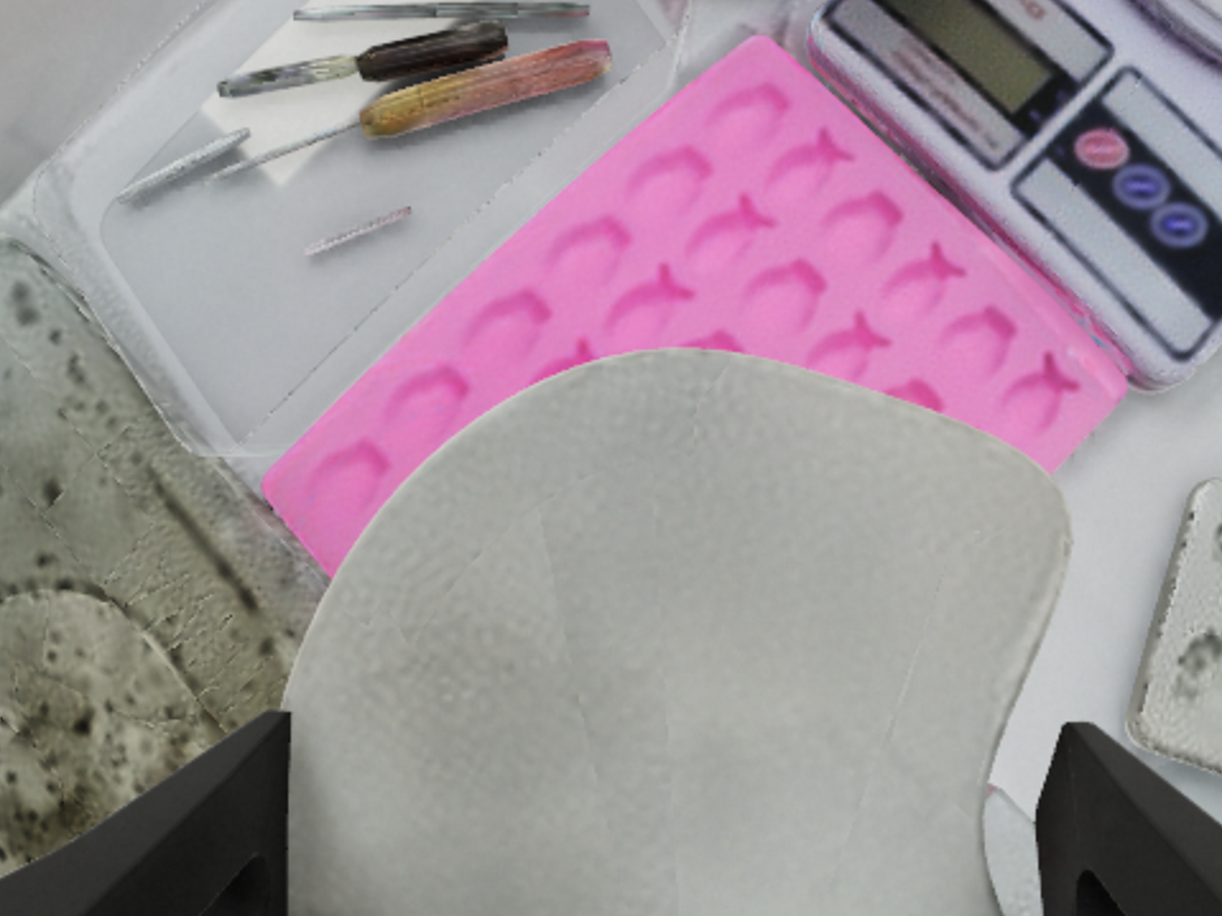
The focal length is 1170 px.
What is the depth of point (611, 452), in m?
0.111
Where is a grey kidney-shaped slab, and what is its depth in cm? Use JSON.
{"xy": [677, 815], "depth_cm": 10.7}
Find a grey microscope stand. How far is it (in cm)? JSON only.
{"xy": [8, 524], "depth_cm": 28.4}
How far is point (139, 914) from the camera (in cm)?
7.6
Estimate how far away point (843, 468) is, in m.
0.111
